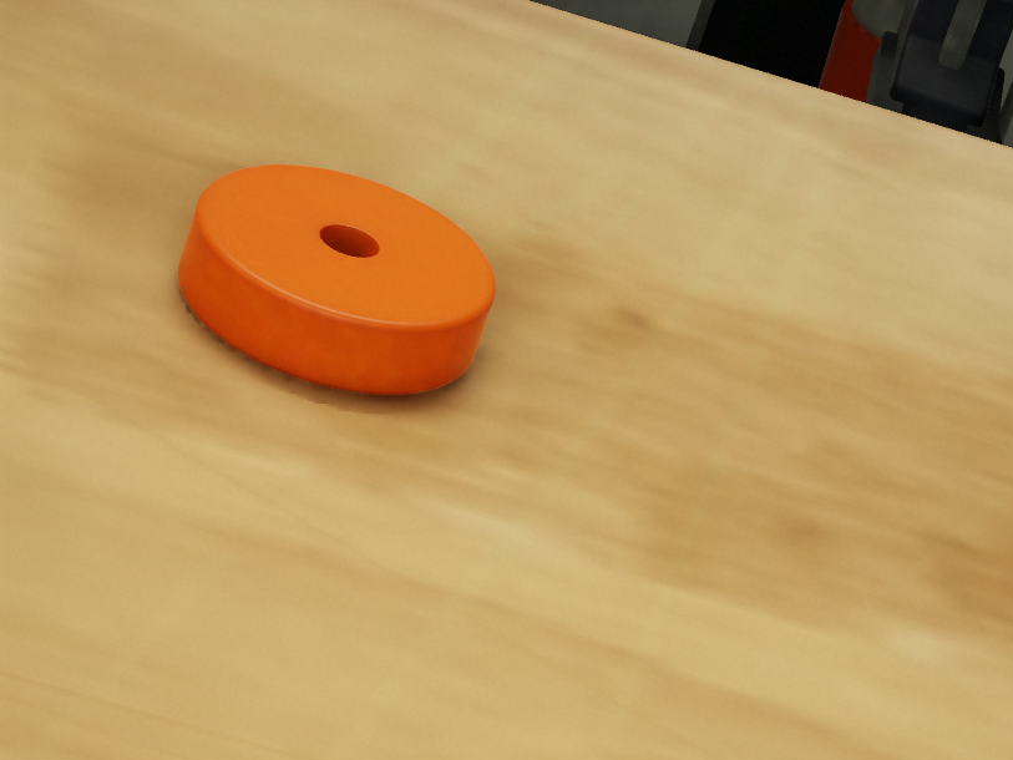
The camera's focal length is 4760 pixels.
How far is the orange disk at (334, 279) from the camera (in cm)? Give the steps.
Real size ≈ 3.6 cm
Opposite edges: (188, 230), (483, 329)
Apparent size = √((483 - 188)² + (329 - 230)²) = 311 px
Distance from the camera = focal length · real size / apparent size = 4760 · 3.6 / 311 = 55.1 cm
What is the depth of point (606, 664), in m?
0.519
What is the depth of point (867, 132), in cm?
66.1
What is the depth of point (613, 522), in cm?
54.6
